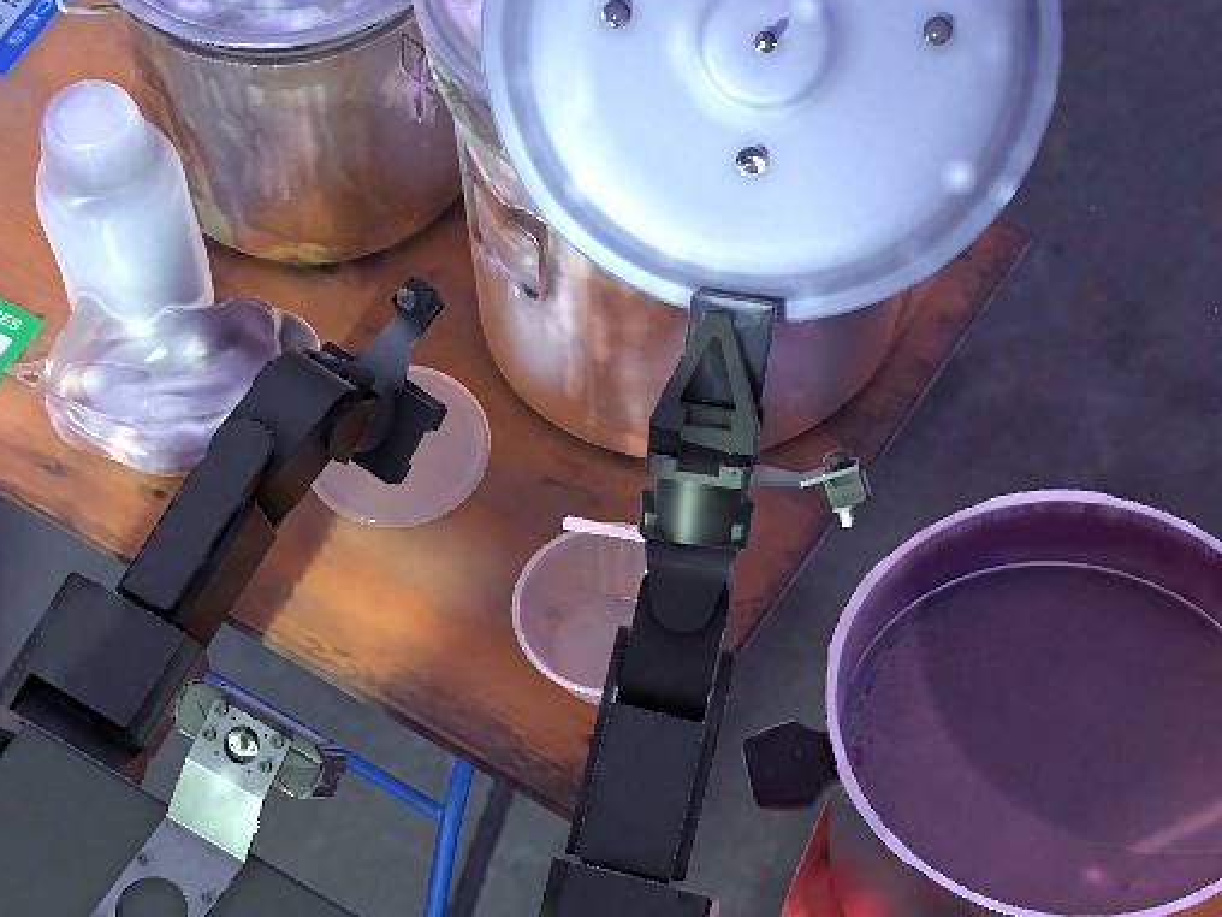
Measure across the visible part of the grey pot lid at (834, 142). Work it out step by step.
True size ≈ 33.2 cm
Edge pixels: (500, 142), (1041, 142)
Size in pixels = 1041 − 500 = 541 px
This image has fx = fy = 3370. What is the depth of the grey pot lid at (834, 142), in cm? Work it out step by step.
Depth = focal length × true size ÷ size in pixels = 3370 × 33.2 ÷ 541 = 206.8 cm
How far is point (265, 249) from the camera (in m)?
2.649
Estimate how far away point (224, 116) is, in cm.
251.4
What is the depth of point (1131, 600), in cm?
250.0
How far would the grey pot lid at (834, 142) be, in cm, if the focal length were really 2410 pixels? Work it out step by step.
Depth = focal length × true size ÷ size in pixels = 2410 × 33.2 ÷ 541 = 147.9 cm
